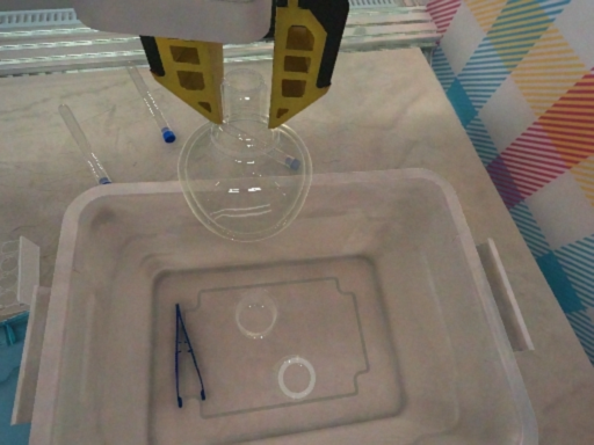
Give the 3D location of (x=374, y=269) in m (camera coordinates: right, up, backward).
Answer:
(0.100, -0.061, -0.460)

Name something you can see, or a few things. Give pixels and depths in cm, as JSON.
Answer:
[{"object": "clear round container", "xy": [260, 311], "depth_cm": 42.1}, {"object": "clear glass flask", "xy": [227, 196], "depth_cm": 18.0}, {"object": "blue tweezers", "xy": [178, 325], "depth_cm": 39.6}, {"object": "clear test tube", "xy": [154, 108], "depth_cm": 51.3}]

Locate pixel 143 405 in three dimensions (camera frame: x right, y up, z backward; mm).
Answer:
(-153, -182, -352)

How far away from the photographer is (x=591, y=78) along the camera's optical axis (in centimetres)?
43.4

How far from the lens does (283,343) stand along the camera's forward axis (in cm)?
41.2

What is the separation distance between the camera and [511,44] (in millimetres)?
536

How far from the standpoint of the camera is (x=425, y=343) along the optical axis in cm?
35.4

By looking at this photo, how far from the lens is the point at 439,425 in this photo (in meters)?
0.317

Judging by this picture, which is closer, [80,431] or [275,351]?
[80,431]

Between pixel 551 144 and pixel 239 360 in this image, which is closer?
pixel 239 360

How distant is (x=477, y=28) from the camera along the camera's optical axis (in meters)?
0.593

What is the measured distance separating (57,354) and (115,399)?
0.293 ft

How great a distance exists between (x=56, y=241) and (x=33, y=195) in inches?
2.99

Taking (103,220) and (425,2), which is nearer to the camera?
(103,220)

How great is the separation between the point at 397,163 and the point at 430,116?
0.122 meters

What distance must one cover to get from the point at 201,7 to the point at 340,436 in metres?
0.363

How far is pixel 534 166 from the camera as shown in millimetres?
533

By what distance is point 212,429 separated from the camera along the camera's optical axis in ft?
1.205
